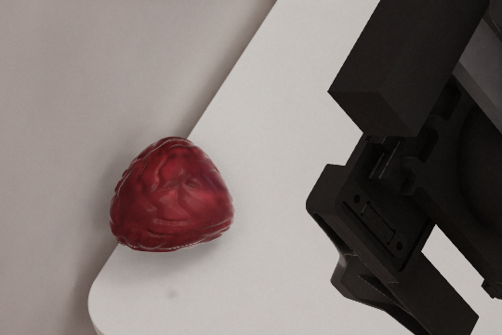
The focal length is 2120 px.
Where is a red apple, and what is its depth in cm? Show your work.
Location: (172, 168)
Edges: (109, 228), (220, 172)
Span in pixels = √((220 - 109)² + (228 - 172)²) = 124 px
Real span ≈ 7.1 cm
Depth = focal length · real span / span in pixels = 2120 · 7.1 / 124 = 121.4 cm
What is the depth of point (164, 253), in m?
1.253
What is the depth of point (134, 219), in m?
1.204
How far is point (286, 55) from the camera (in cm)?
131.1
